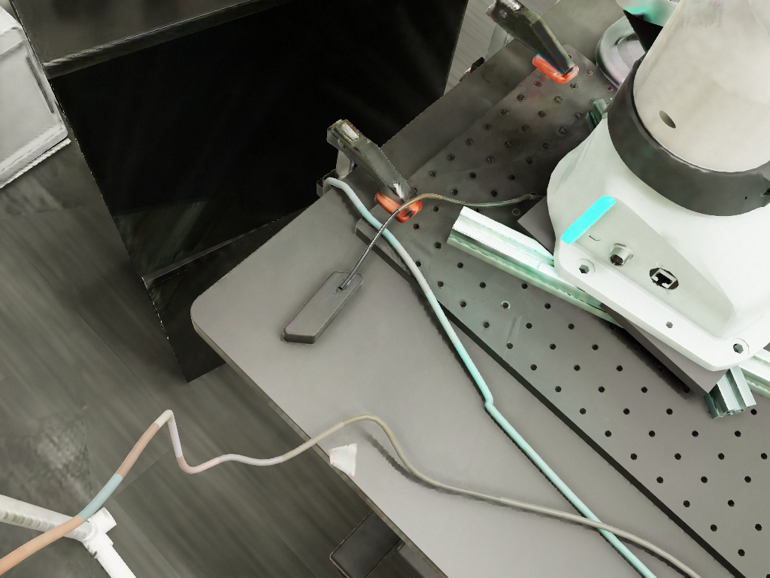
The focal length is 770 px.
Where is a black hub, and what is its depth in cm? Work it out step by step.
Pixel: (333, 297)
Edges: (311, 297), (335, 317)
Apparent size = sqrt((335 - 311)^2 + (317 - 297)^2) = 31 px
Real size: about 2.5 cm
Depth = focal length * real size / apparent size = 770 * 2.5 / 31 = 62.1 cm
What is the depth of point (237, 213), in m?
1.122
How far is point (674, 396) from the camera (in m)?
0.618
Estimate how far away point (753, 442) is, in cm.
61.0
